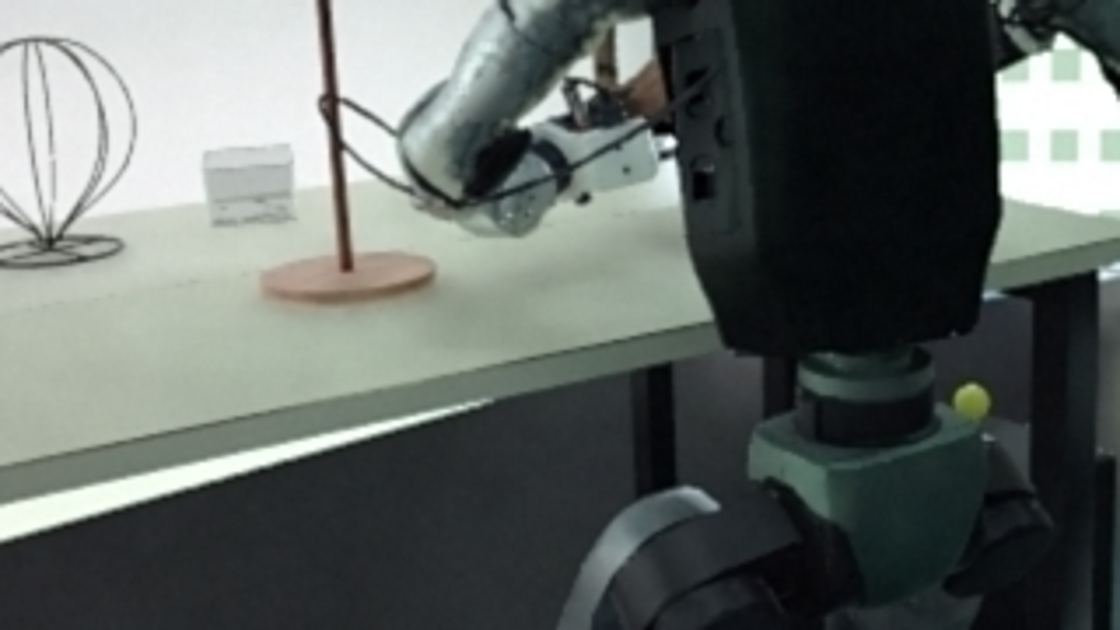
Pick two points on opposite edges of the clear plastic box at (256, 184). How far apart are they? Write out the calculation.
Physical size: about 8.8 cm
Edges: (203, 189), (293, 182)
Size in pixels = sqrt((293 - 203)^2 + (189 - 182)^2) = 90 px
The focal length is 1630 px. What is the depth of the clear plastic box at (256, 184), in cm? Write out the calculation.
Distance from the camera = focal length * physical size / size in pixels = 1630 * 8.8 / 90 = 159.4 cm
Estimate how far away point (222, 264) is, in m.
1.456
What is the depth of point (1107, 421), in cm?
282.2
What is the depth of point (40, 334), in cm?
123.5
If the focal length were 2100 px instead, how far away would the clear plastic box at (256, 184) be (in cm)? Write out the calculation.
Distance from the camera = focal length * physical size / size in pixels = 2100 * 8.8 / 90 = 205.3 cm
